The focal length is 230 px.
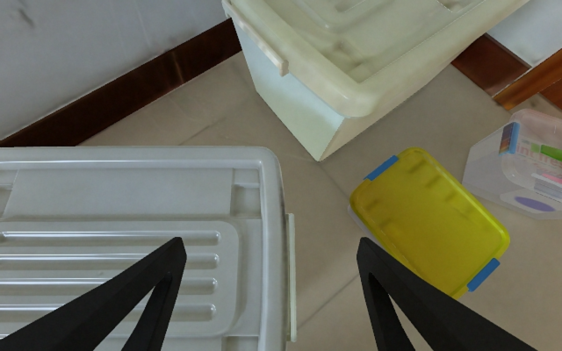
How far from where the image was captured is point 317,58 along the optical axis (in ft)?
1.071

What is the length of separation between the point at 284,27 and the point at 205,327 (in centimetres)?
43.1

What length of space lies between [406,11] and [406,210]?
36.0 centimetres

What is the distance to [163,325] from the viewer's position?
91 mm

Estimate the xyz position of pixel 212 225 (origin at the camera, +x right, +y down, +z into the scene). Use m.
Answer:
(-0.099, 0.072, 0.332)

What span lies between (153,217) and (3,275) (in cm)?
20.3

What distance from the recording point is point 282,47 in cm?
34.1

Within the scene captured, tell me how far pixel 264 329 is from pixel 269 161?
22.4 cm

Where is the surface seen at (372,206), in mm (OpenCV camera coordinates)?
(193, 65, 483)

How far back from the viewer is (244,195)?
0.363 metres

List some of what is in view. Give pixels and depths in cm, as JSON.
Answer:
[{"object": "small clear box", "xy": [483, 154], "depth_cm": 61.7}, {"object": "white storage box", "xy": [292, 339], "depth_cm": 28.9}, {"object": "yellow-lidded box", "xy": [476, 284], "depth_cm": 43.0}, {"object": "cream storage box", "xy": [270, 72], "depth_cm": 50.4}]

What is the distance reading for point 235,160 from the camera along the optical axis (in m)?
0.356

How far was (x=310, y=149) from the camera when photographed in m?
0.655

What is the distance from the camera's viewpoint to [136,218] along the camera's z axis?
0.342 metres

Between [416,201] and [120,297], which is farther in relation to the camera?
[416,201]

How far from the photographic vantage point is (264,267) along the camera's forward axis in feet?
1.031

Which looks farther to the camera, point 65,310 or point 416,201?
point 416,201

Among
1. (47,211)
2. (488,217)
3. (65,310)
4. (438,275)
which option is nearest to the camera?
(65,310)
